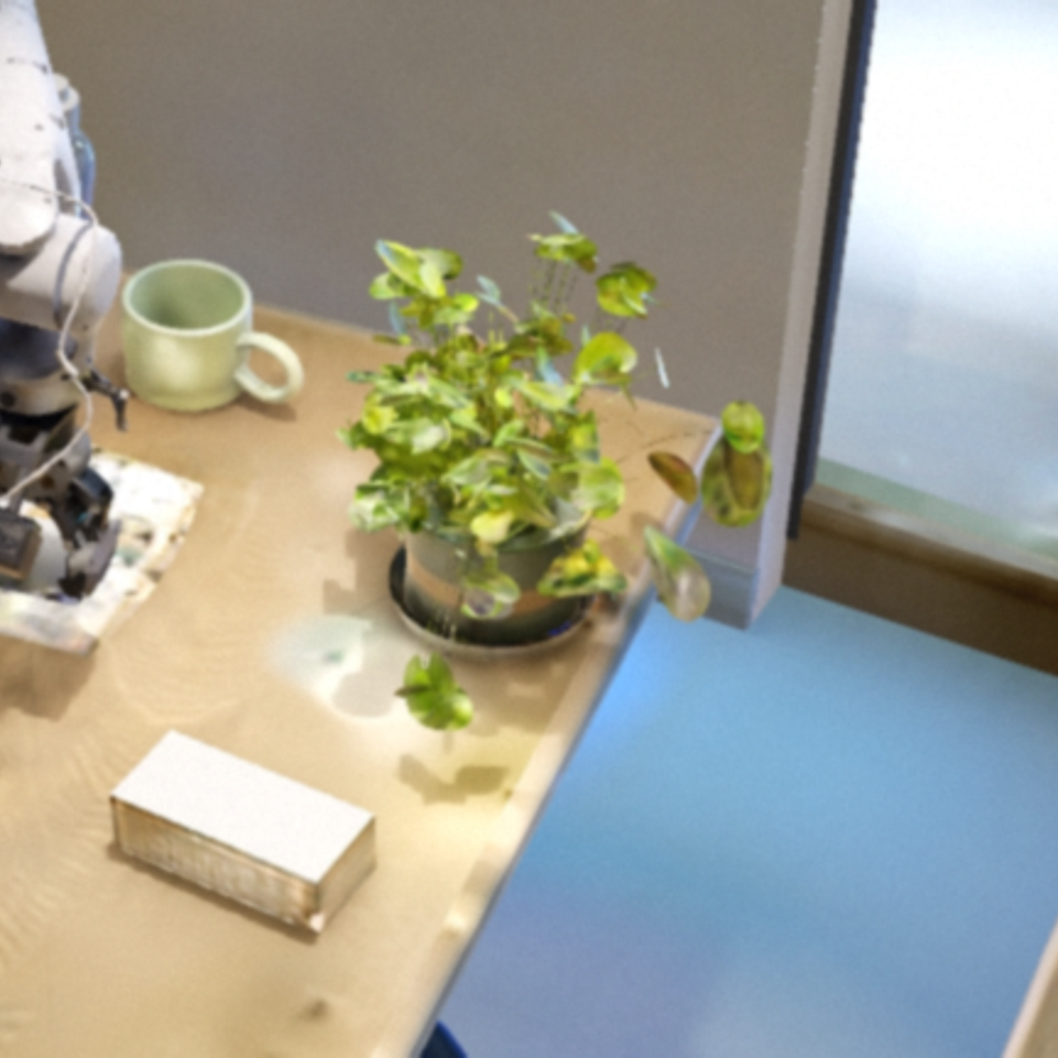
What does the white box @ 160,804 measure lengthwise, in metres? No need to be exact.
0.2
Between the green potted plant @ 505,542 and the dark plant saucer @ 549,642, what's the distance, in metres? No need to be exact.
0.1
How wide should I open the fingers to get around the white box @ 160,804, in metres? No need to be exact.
0.1
